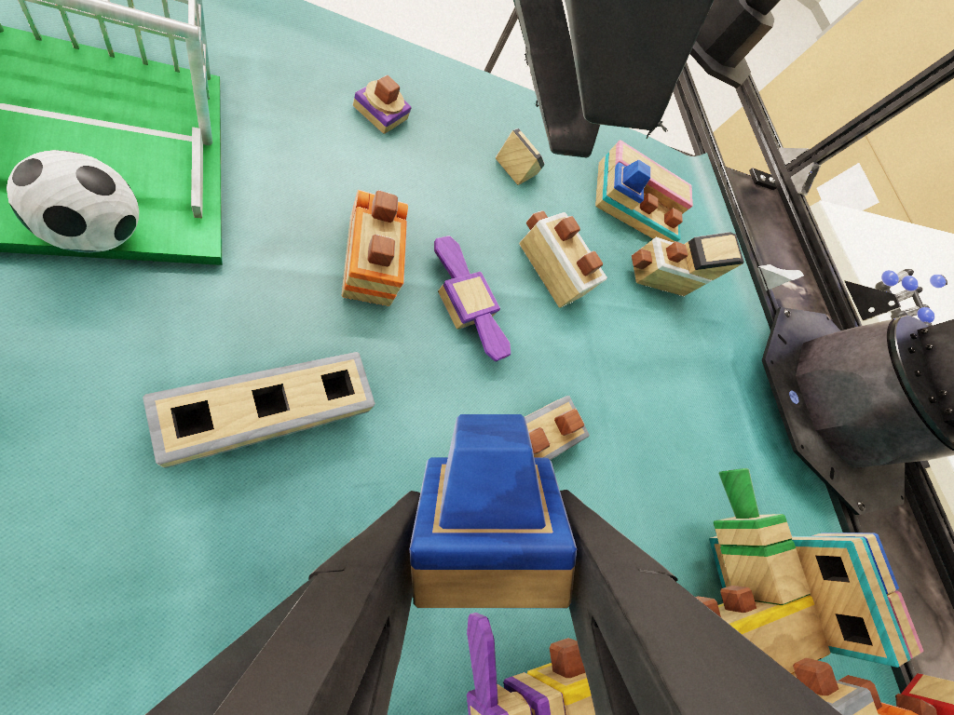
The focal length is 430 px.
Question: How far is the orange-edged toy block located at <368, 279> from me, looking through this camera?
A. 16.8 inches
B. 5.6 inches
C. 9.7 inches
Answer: C

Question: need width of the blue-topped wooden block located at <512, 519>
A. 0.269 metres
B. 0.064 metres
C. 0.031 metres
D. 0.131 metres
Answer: C

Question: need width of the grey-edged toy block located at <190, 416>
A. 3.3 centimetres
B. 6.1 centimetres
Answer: A

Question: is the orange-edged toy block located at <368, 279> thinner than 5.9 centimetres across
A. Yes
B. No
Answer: A

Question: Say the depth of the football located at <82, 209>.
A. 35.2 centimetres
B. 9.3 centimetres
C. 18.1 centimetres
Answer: C

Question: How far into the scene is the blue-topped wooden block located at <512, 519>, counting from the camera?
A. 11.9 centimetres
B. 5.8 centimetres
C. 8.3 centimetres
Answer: C

